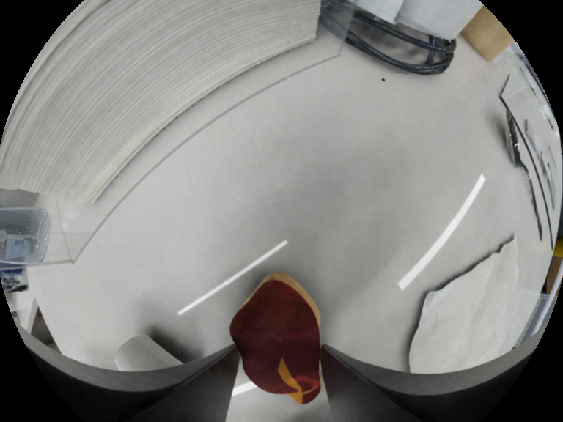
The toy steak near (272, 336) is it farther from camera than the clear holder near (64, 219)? No.
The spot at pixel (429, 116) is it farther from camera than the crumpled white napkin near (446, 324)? Yes.
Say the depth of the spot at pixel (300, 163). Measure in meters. Estimated at 0.116 m.
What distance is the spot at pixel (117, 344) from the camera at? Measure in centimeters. The spot at pixel (117, 344) sits about 10.4 cm away.
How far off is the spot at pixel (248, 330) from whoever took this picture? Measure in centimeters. It's about 8.7 cm away.
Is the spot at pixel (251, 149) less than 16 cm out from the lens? Yes.
